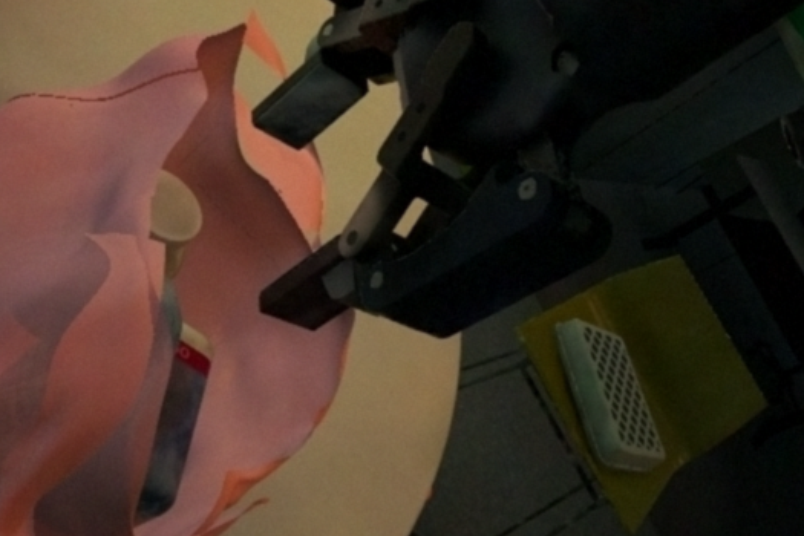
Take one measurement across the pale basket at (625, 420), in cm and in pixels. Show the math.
True size ~ 31.2 cm
Opposite edges: (579, 320), (636, 473)
Apparent size = sqrt((636 - 579)**2 + (473 - 320)**2) = 163 px
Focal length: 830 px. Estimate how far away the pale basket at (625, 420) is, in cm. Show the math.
Distance from the camera = focal length * true size / apparent size = 830 * 31.2 / 163 = 158.9 cm
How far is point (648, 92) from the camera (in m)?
0.205
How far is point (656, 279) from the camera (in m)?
1.787
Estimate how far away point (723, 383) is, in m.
1.766
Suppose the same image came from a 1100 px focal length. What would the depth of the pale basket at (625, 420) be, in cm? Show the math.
Distance from the camera = focal length * true size / apparent size = 1100 * 31.2 / 163 = 210.6 cm
